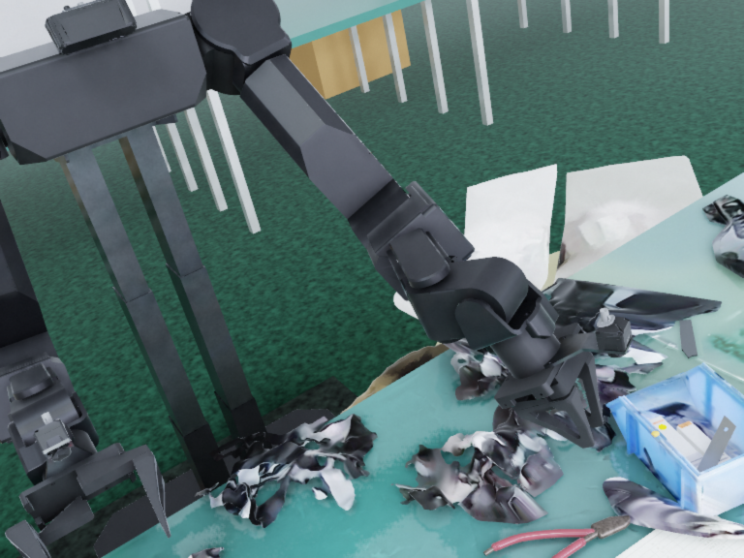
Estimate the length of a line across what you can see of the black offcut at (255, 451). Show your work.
Physical span ≈ 12.2 cm
Opposite edges: (214, 458), (305, 444)
Span in pixels = sqrt((305 - 214)^2 + (458 - 444)^2) = 92 px
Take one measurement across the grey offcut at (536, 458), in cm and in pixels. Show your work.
Physical span ≈ 5.2 cm
Opposite edges: (514, 470), (551, 450)
Span in pixels = sqrt((551 - 514)^2 + (470 - 450)^2) = 42 px
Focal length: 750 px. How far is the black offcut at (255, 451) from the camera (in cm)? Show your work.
Distance = focal length * physical span / span in pixels = 750 * 12.2 / 92 = 99.5 cm
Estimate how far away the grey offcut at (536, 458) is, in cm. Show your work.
Distance = focal length * physical span / span in pixels = 750 * 5.2 / 42 = 92.9 cm
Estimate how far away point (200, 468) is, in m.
1.373
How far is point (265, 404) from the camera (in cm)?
233.3
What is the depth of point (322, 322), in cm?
266.6
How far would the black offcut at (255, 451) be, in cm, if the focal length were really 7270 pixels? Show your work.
Distance = focal length * physical span / span in pixels = 7270 * 12.2 / 92 = 964.1 cm
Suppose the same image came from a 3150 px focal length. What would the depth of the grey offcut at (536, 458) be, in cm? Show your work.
Distance = focal length * physical span / span in pixels = 3150 * 5.2 / 42 = 390.0 cm
